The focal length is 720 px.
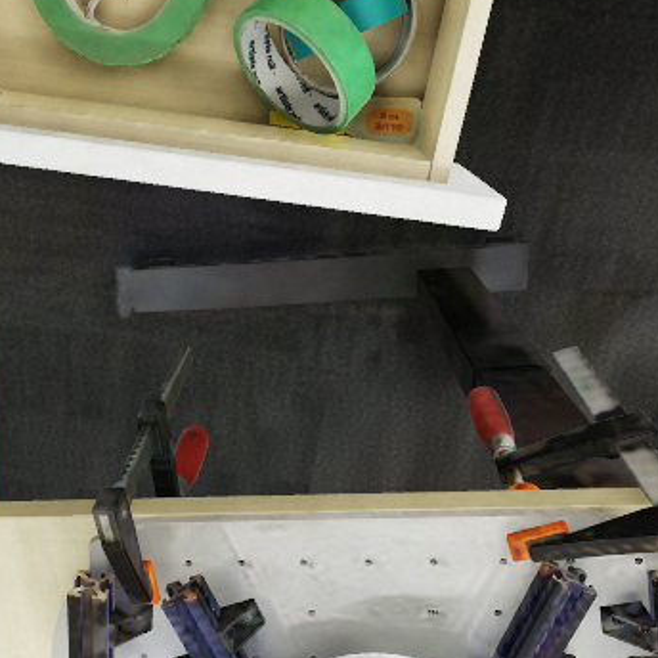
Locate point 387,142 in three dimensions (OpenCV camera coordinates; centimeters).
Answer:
(3.6, -12.5, 51.9)

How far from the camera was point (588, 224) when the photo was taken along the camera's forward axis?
4.283 ft

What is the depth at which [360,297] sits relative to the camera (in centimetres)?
124.1

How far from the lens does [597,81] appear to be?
1.231 meters

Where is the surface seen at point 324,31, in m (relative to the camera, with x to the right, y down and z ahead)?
(-0.005, -0.162, 0.420)

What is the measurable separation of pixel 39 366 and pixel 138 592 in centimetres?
102.1

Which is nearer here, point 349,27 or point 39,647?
point 349,27

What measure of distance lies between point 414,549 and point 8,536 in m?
0.264

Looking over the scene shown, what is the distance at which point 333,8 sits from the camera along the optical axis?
42.3 cm

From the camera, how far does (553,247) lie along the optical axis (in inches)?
51.81

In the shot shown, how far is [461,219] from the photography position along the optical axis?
44.6cm

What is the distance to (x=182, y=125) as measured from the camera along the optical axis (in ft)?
1.495

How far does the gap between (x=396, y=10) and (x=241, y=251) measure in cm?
86.5

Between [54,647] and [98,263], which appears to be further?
[98,263]

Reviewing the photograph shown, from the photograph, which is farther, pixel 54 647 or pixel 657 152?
pixel 657 152

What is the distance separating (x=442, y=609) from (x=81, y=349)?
104.0 cm

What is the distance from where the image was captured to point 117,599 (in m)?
0.457

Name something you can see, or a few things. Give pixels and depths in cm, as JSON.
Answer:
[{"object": "green tape", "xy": [291, 0], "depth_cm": 42.3}, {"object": "teal tape roll", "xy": [370, 12], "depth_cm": 43.9}]
